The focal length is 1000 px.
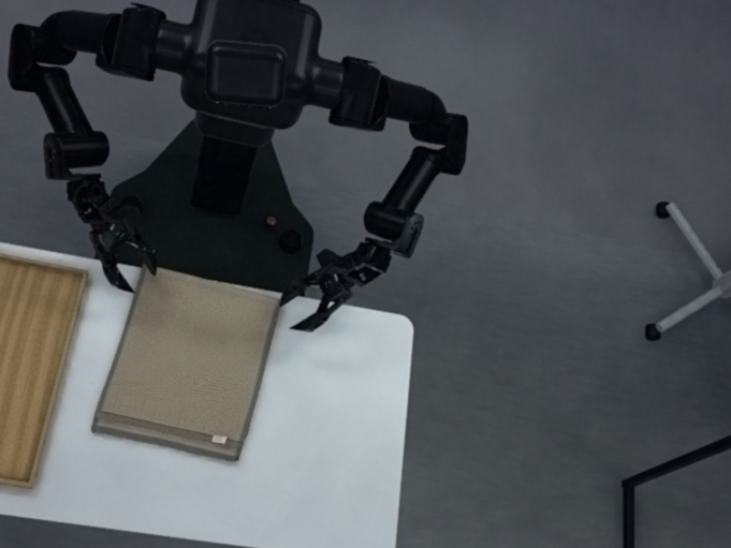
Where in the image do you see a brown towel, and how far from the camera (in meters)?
(206, 361), 2.306 meters

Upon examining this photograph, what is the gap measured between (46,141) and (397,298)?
1.539m

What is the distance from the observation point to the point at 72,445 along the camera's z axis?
7.132 feet

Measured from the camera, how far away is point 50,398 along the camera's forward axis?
7.143 ft

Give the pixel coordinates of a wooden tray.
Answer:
(72,326)

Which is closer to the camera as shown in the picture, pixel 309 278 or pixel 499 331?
pixel 309 278

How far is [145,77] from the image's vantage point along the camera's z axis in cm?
198.8

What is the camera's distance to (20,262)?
90.08 inches

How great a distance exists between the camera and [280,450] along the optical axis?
2274mm

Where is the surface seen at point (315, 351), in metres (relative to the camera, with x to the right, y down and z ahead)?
(-0.120, 0.183, 2.386)

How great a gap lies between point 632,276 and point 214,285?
183.0 cm

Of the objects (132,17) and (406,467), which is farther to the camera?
(406,467)

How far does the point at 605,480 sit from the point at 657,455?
0.222m

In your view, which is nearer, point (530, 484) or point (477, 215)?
point (530, 484)

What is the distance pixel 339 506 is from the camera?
225.6 centimetres

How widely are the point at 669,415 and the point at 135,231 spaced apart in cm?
206.4

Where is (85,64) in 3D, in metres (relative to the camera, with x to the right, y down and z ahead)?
(-0.951, -0.711, 3.417)

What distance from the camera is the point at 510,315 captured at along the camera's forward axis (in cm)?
345.0

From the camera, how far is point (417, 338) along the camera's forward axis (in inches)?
131.26
